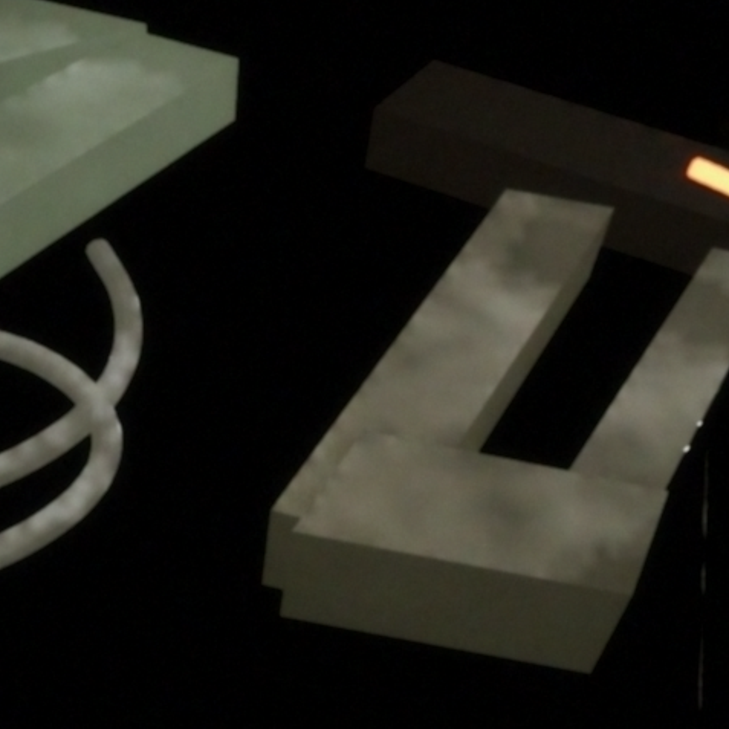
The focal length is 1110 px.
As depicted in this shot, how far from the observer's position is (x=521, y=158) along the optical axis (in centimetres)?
44.7

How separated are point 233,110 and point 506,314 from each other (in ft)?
0.598

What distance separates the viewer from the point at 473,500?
0.987 ft

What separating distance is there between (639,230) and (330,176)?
130 mm

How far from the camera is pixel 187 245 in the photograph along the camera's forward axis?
424mm

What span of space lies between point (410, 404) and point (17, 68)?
0.223 metres

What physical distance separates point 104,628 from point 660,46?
447 millimetres

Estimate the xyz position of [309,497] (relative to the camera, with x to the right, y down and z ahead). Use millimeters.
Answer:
(-15, 36, 301)

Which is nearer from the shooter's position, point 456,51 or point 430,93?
point 430,93

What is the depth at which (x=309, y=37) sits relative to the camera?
0.551 metres

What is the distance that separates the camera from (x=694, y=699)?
31.2 cm

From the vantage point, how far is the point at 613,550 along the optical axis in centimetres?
29.5

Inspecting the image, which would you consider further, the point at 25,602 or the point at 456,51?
the point at 456,51

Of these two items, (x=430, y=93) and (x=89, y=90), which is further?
(x=430, y=93)

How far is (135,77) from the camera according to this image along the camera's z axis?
0.447 m

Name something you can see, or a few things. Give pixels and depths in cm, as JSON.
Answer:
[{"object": "u-shaped block", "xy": [557, 596], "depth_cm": 29.0}]

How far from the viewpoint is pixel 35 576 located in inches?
12.29

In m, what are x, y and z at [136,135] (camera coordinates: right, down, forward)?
(-0.087, -0.088, 0.430)
